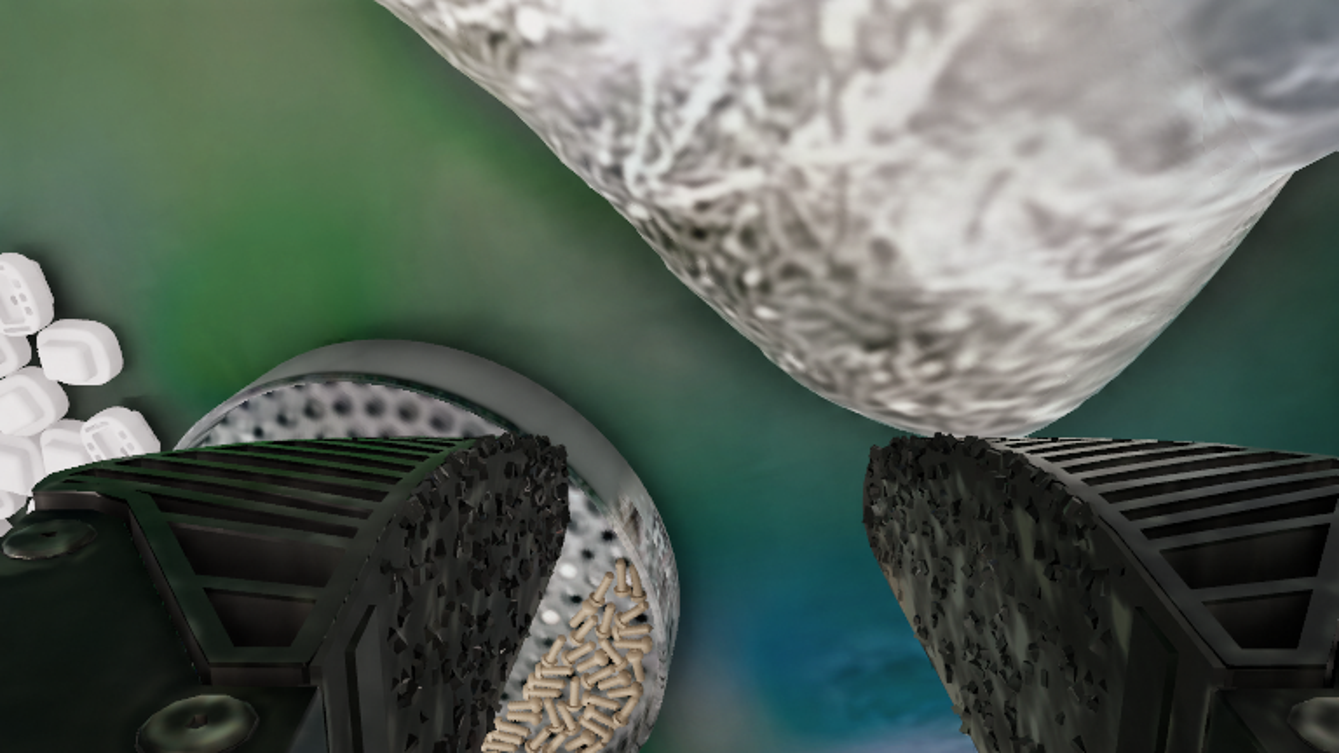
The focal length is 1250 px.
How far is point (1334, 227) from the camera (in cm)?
20.0
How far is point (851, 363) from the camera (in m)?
0.20
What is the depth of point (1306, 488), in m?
0.08
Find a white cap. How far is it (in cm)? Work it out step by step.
Location: (77, 349)
Edges: (79, 320), (79, 385)
Apparent size = 385 - 320 = 65 px
Actual size ≈ 1.3 cm
Distance = focal length * actual size / apparent size = 1250 * 1.3 / 65 = 25.0 cm
